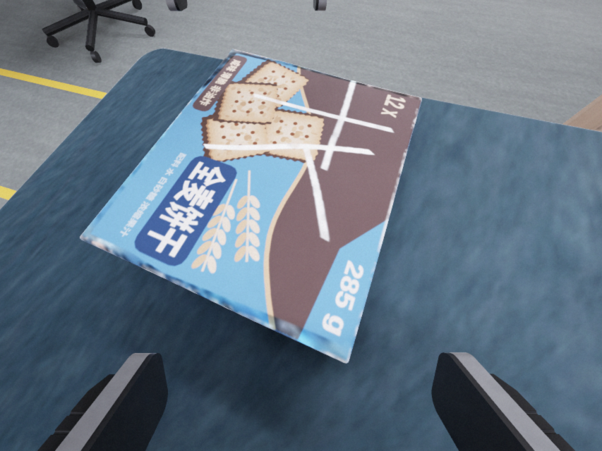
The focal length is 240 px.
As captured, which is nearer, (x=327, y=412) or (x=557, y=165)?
(x=327, y=412)

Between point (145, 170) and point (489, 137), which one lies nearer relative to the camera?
point (145, 170)

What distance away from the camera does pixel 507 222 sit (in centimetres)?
18.4

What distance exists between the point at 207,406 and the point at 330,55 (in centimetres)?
172.3

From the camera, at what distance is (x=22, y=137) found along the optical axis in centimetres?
111.6

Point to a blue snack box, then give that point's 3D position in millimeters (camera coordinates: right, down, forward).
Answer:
(224,212), at (-41, -7, 124)

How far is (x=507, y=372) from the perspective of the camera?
0.144 m

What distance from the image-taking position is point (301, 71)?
6.79 inches

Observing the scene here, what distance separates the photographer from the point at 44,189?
18.2 centimetres

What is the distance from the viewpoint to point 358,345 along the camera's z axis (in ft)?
0.479

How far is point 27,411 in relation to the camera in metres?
0.124

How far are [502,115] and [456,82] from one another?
1.466m

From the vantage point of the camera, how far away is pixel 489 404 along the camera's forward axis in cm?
5.9

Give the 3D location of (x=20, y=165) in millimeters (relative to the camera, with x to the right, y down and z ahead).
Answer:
(-1302, -276, 1044)

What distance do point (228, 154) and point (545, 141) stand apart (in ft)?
0.861

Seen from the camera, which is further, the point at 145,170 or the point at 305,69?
the point at 305,69

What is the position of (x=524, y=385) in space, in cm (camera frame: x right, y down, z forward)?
(12.2, 8.9, 14.2)
